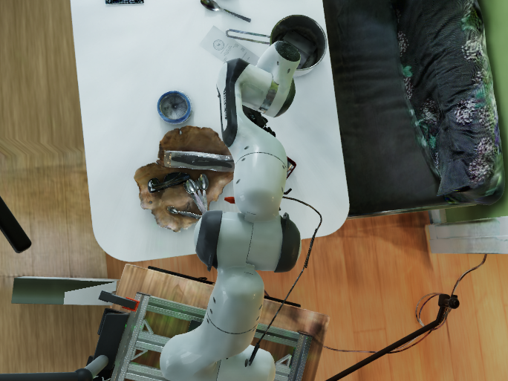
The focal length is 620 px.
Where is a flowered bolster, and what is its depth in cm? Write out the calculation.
Location: (419, 3)
Edge pixels: (406, 90), (491, 74)
Size in the image = sqrt((491 - 406)^2 + (90 - 74)^2) = 86 px
Physical size ≈ 30.3 cm
Distance from the camera = focal length * physical size / size in the image = 620 * 30.3 / 86 = 218.4 cm
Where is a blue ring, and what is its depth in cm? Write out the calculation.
Location: (159, 108)
Edge pixels: (166, 92), (181, 122)
Size in the image = sqrt((181 - 166)^2 + (122 - 92)^2) = 34 px
Physical size ≈ 9.9 cm
Distance from the camera = focal length * physical size / size in the image = 620 * 9.9 / 34 = 180.5 cm
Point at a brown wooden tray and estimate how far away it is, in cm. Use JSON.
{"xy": [189, 137], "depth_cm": 180.0}
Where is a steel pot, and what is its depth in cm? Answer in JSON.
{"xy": [305, 30], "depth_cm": 192.6}
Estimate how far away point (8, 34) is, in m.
2.478
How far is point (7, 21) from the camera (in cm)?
248.4
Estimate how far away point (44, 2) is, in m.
2.523
